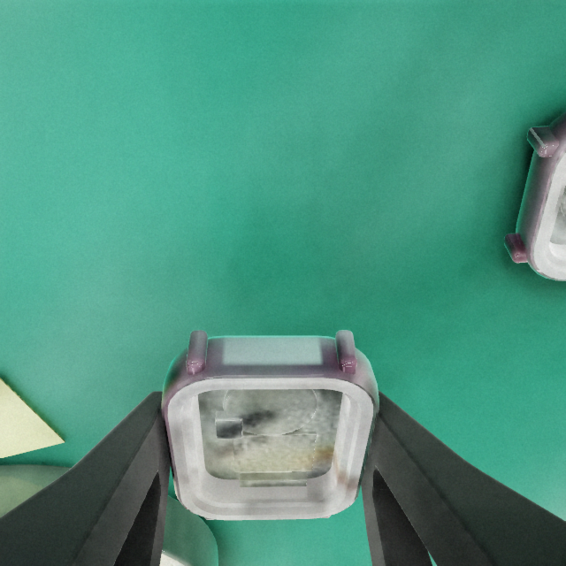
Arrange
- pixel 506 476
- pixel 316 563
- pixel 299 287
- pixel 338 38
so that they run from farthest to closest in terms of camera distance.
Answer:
pixel 316 563, pixel 506 476, pixel 299 287, pixel 338 38

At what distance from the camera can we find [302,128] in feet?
0.364

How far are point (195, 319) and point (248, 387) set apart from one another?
2.16 inches

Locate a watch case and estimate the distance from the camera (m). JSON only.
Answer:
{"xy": [239, 435], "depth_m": 0.106}

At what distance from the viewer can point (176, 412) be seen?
0.094 meters

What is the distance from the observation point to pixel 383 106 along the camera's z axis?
0.356 ft

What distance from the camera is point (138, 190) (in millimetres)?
119

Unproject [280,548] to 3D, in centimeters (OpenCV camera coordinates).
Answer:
(-0.1, 10.0, 22.2)

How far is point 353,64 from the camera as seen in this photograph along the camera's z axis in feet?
0.339

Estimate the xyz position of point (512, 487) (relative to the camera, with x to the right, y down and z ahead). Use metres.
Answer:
(0.076, 0.068, 0.197)

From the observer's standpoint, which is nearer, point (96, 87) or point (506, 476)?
point (96, 87)

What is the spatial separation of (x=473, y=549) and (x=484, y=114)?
0.257 feet

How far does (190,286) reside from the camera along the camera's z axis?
0.446 ft

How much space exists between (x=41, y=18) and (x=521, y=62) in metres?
0.082

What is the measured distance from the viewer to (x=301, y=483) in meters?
0.119

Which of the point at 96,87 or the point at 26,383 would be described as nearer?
the point at 96,87

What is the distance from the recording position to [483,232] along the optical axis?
0.128 m

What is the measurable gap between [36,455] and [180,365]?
0.110m
